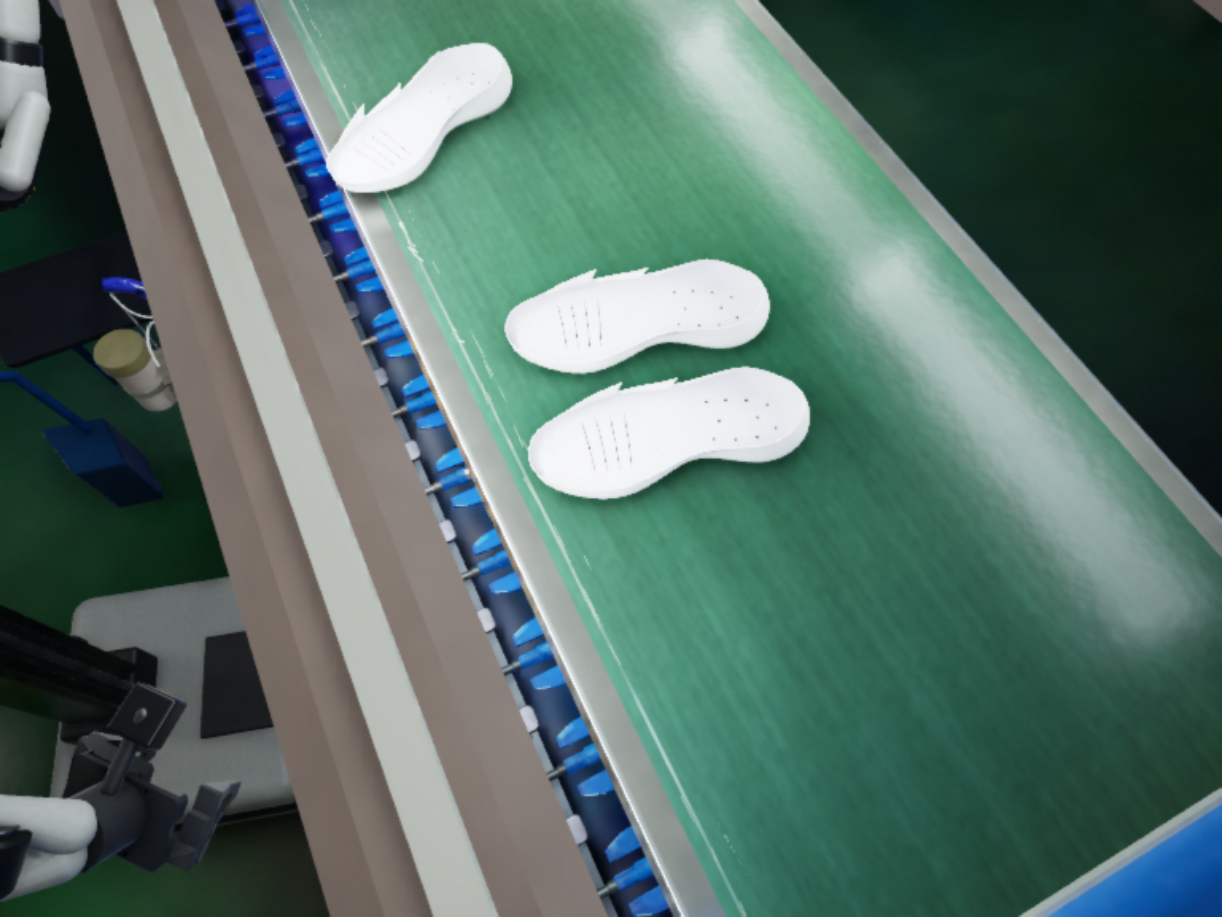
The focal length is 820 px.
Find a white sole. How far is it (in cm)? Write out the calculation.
Pixel: (614, 452)
Endpoints: (530, 462), (804, 395)
Apparent span = sqrt((804 - 530)^2 + (462 - 395)^2) = 282 px
True span ≈ 24.8 cm
Depth = focal length * true span / apparent span = 820 * 24.8 / 282 = 72.1 cm
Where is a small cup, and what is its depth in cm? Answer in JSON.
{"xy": [128, 362], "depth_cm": 124.8}
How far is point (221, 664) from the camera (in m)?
1.628
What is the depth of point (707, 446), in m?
0.717
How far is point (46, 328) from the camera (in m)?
1.687
